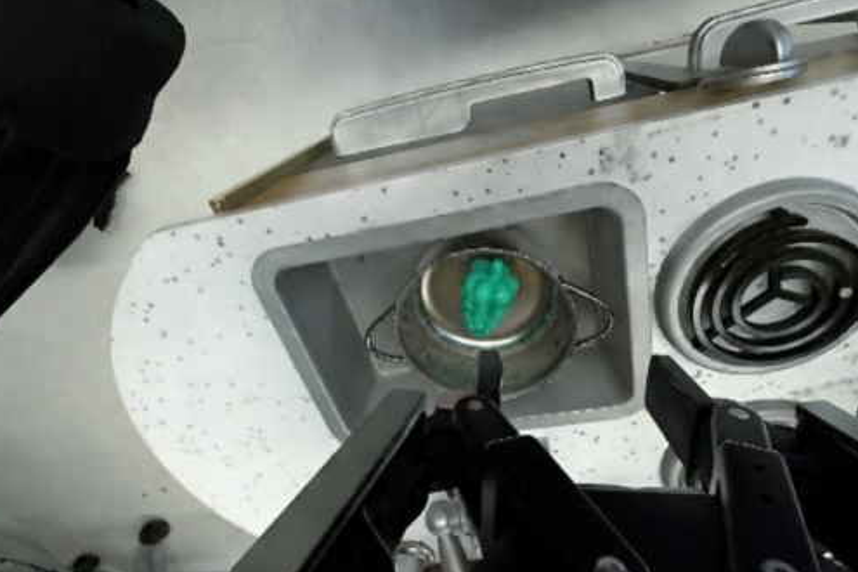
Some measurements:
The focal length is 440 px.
Input: Side offset from my fingertips to the spot at pixel (631, 382)?
(A) 7.3 cm left (B) 7.3 cm right
Output: (B) 7.3 cm right
Input: How far ahead of your fingertips is the spot at pixel (411, 198), counting only the way the gripper faces?
(A) 6.1 cm (B) 10.9 cm
Output: (B) 10.9 cm
Input: Looking at the image, is the spot at pixel (411, 198) situated on the gripper's left or right?
(A) left (B) right
Output: (A) left
Input: How far do I need to slide sideways to line up with the spot at pixel (208, 470)?
(A) 27.7 cm left (B) 27.7 cm right
Output: (A) 27.7 cm left
Input: What's the remaining forward stroke to the spot at pixel (208, 470)?
(A) 16.8 cm (B) 30.7 cm (C) 9.2 cm
Output: (A) 16.8 cm
